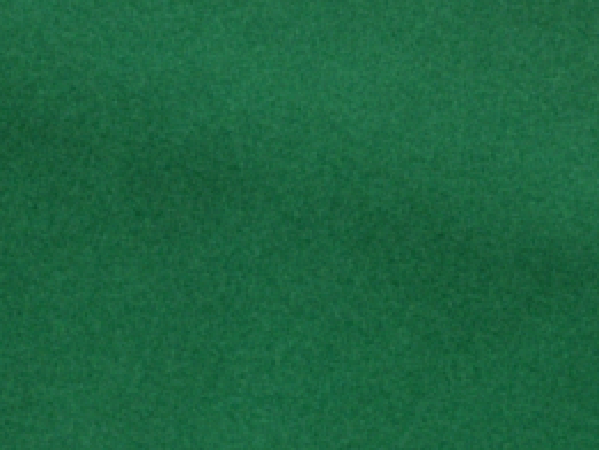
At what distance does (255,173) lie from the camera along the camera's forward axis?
74.7 cm

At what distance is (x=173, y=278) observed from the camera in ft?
2.265

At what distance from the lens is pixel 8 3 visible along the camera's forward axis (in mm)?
776

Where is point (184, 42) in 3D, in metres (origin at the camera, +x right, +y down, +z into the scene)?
(-0.083, -0.131, 0.793)

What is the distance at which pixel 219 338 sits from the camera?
2.218 ft

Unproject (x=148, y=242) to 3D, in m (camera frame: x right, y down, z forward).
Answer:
(-0.098, 0.011, 0.700)

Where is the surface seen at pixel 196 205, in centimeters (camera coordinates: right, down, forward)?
(-6.9, -1.3, 72.3)

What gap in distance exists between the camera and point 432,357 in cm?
70.3

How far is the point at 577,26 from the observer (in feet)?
2.915

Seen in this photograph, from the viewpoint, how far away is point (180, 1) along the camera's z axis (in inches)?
31.98

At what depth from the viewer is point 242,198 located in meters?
0.734

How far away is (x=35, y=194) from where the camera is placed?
0.700 m
